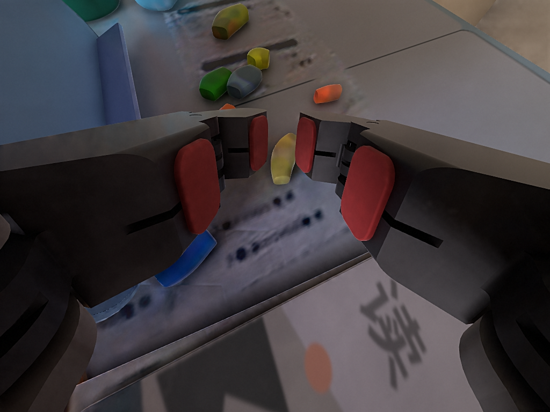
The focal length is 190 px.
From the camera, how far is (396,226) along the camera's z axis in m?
0.06

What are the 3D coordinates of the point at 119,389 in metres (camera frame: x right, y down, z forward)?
(-0.086, 0.102, 0.106)

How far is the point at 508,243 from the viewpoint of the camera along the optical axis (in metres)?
0.04

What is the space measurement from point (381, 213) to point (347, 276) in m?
0.08

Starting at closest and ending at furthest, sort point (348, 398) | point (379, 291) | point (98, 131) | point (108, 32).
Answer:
point (98, 131), point (348, 398), point (379, 291), point (108, 32)

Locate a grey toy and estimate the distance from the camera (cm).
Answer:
[253,75], 21.0 cm

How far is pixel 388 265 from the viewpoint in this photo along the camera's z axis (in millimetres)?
66

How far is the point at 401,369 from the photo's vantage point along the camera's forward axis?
0.11 m

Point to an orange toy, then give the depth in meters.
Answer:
(335, 90), 0.206 meters

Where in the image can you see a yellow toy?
(279, 174)

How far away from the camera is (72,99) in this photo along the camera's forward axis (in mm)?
149

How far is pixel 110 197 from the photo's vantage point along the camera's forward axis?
4.7cm

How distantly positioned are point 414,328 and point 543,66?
1.32 metres

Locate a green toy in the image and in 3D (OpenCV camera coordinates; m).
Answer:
[212,85], at (-0.066, -0.128, 0.203)

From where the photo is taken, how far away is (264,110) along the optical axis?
0.14 meters

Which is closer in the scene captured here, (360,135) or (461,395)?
(360,135)

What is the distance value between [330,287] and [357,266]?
24 millimetres

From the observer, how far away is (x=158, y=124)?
0.243 ft

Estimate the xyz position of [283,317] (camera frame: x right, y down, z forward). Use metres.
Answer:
(0.005, 0.068, 0.117)

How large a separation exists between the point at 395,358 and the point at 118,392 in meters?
0.15

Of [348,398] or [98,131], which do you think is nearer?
[98,131]
